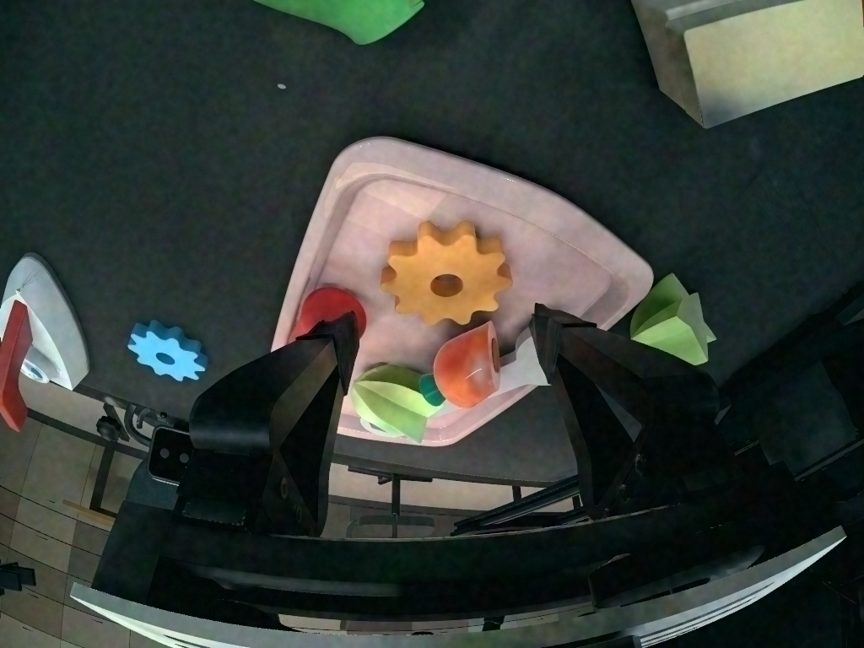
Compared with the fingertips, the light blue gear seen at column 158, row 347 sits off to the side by 165 mm left.
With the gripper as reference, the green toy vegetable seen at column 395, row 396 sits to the left.
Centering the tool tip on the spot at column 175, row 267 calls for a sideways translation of 126 mm left.
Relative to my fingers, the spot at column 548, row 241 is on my right.
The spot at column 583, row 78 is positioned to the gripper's right.
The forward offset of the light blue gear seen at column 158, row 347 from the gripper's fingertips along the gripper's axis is 35 mm.
